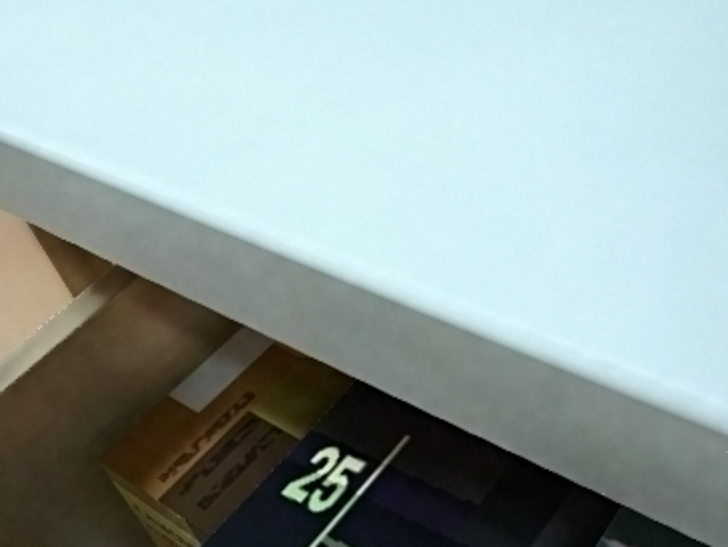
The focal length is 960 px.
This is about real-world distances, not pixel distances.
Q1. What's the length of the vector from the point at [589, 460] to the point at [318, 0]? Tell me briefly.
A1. It's about 14.6 cm.

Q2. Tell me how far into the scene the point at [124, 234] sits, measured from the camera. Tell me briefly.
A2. Somewhere near 22.8 cm.

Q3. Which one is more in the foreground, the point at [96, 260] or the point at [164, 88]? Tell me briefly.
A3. Pretty sure it's the point at [164, 88].

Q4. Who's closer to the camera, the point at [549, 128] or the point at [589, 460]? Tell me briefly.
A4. The point at [589, 460] is closest.

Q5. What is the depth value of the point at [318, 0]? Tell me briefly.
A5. About 25.2 cm.

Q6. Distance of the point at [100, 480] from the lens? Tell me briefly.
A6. 32.3 cm or so.

